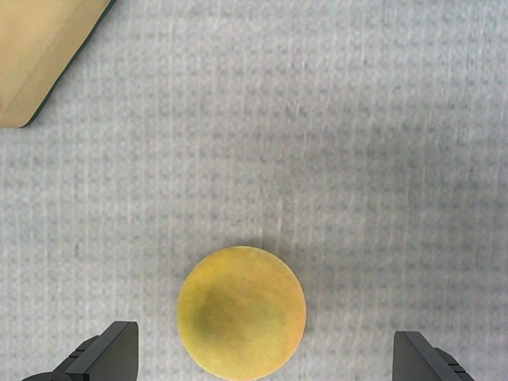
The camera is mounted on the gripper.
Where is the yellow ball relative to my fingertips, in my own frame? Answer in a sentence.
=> Relative to the gripper's fingertips, the yellow ball is positioned 1.8 centimeters to the left, 0.2 centimeters up and 3.0 centimeters forward.
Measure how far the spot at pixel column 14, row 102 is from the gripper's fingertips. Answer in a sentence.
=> Distance from the claw tips to the spot at pixel column 14, row 102 is estimated at 16.8 centimeters.
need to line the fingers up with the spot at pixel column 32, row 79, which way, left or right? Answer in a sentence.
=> Aligning the TCP with the spot at pixel column 32, row 79 requires a shift to the left.
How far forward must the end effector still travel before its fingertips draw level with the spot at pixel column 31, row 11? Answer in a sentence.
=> The remaining forward travel before the fingers are even with the spot at pixel column 31, row 11 is 5.9 centimeters.
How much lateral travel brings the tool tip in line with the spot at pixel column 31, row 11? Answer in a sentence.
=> Lining my fingers up with the spot at pixel column 31, row 11 takes a sideways move of 11.3 centimeters to the left.
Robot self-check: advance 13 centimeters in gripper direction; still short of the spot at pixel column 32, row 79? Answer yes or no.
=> no
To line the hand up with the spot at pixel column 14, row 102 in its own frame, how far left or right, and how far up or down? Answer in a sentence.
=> The in-plane displacement from the gripper axis to the spot at pixel column 14, row 102 amounts to 12.5 centimeters to the left and 9.4 centimeters up.
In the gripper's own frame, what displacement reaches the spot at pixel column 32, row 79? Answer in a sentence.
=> The fingertips will meet the spot at pixel column 32, row 79 after a gripper-frame move of 11.7 centimeters to the left, 10.5 centimeters up and 6.4 centimeters forward.
